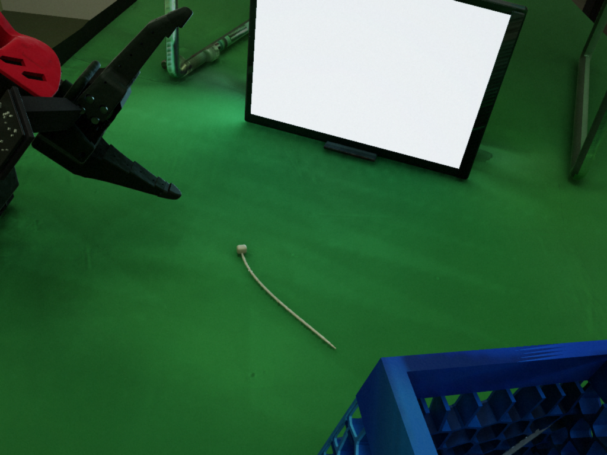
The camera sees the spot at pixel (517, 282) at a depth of 18.6 in.
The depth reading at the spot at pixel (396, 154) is 23.0 in.
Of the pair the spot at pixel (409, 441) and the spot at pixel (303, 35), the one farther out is the spot at pixel (303, 35).
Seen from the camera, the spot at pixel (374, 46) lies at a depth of 20.7 in.
